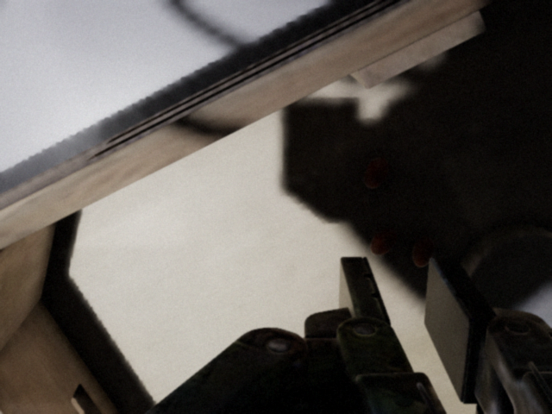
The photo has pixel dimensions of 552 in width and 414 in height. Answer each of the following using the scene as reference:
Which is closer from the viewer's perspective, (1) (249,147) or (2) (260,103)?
(2) (260,103)

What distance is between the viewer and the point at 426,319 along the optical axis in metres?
0.17

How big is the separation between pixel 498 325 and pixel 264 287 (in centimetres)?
10.1

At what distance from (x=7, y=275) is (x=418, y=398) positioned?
4.71 inches

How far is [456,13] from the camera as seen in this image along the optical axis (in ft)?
0.45

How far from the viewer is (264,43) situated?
0.623ft

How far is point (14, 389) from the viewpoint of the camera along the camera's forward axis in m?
0.18

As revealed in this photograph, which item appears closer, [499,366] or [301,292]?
[499,366]

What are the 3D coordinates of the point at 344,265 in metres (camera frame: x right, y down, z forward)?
(0.018, 0.015, 0.161)

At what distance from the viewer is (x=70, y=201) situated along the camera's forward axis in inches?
5.95

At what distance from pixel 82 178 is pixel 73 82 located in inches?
2.23

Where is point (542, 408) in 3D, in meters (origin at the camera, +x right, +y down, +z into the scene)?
(0.042, 0.032, 0.097)

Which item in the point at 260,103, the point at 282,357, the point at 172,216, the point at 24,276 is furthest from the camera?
the point at 172,216

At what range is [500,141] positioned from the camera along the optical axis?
0.648ft

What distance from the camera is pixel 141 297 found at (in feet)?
0.70

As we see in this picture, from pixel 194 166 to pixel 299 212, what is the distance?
3.8cm

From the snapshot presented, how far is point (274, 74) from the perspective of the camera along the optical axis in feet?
0.47
